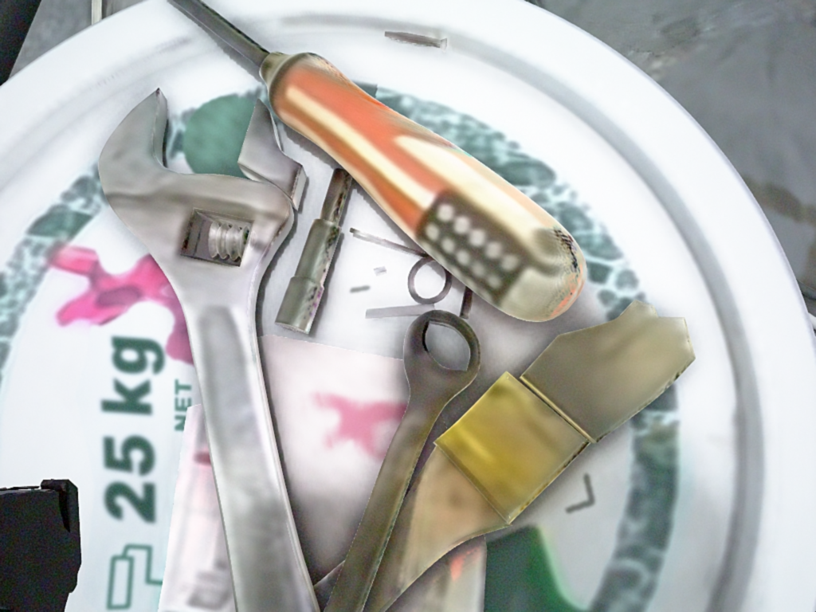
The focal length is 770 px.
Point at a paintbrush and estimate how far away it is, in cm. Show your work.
Pixel: (628, 362)
Opposite edges: (471, 406), (544, 489)
Apparent span = sqrt((544 - 471)^2 + (489 - 406)^2) = 111 px
Physical span ≈ 3.2 cm
Distance = focal length * physical span / apparent span = 770 * 3.2 / 111 = 22.2 cm
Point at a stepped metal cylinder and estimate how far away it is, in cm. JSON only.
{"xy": [301, 307], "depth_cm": 24.2}
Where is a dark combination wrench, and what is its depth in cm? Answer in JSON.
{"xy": [433, 397], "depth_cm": 23.6}
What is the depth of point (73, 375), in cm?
25.0
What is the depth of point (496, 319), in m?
0.250
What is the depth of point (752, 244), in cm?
23.2
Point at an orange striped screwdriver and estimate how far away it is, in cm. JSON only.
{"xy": [450, 219], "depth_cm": 22.2}
